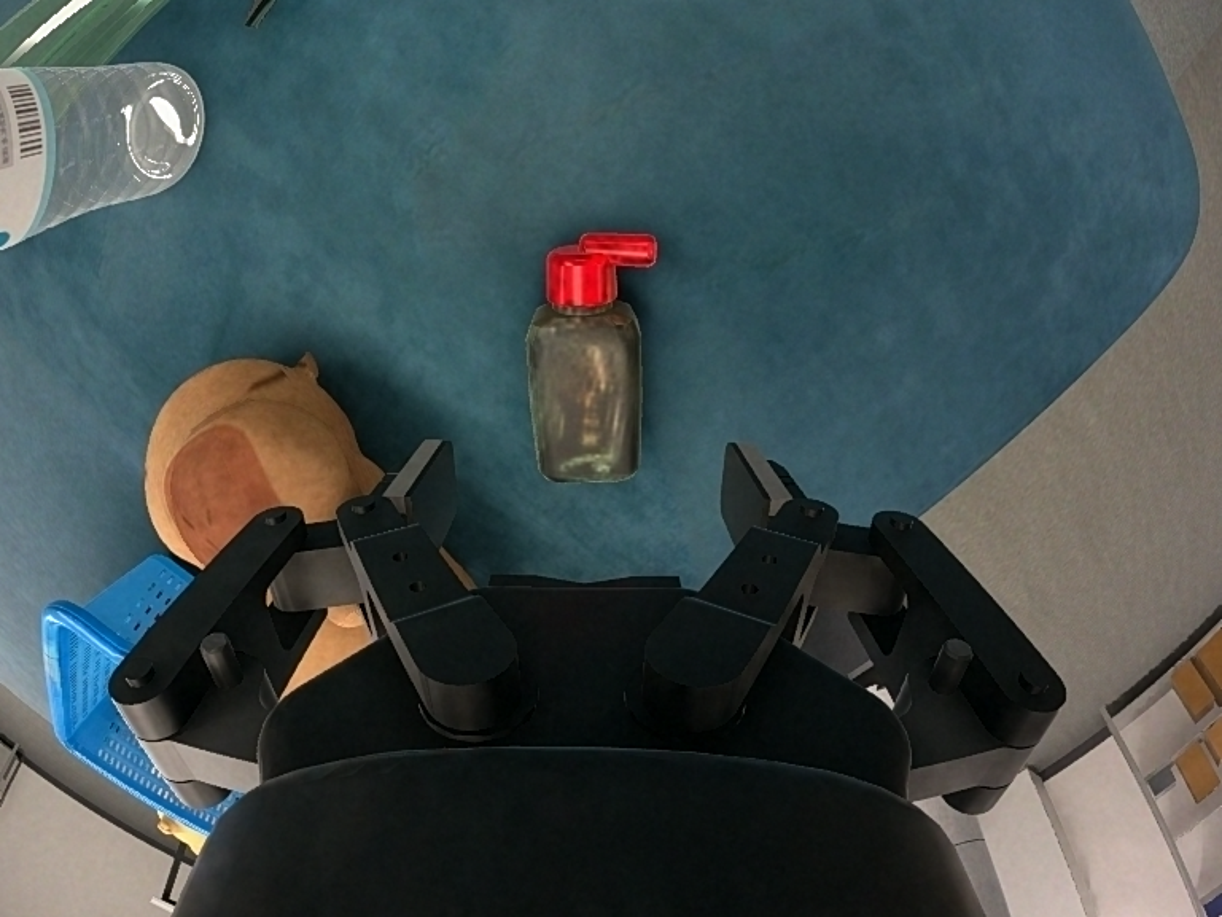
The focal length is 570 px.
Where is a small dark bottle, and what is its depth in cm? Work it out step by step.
Location: (594, 331)
Opposite edges: (526, 352), (641, 361)
Size in the image = sqrt((641 - 526)^2 + (361 - 352)^2) = 115 px
Physical size: about 4.5 cm
Distance from the camera = focal length * physical size / size in the image = 570 * 4.5 / 115 = 22.3 cm
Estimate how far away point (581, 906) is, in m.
0.019
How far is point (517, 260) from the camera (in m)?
0.227
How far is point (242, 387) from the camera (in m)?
0.195
